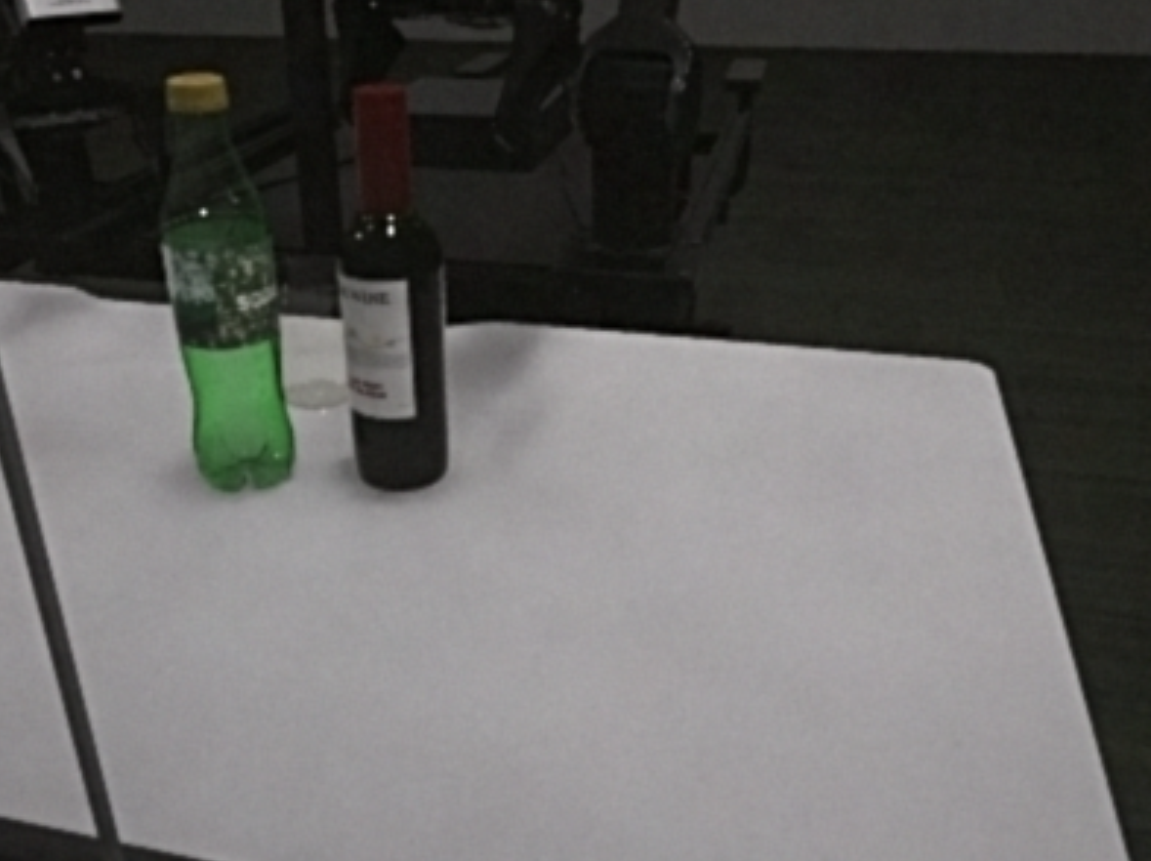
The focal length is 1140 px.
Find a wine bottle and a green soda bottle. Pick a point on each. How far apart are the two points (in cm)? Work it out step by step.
Wine bottle: pixel (385, 443), depth ≈ 68.8 cm
Green soda bottle: pixel (221, 209), depth ≈ 62.5 cm
Difference in the image plane ≈ 15.2 cm
Depth difference = 68.8 − 62.5 = 6.3 cm
Distance = √(difference in the image plane² + depth difference²) = √(15.2² + 6.3²) = 16.5 cm
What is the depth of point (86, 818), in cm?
47.0
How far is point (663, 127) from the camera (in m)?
0.915
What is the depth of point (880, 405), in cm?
80.8
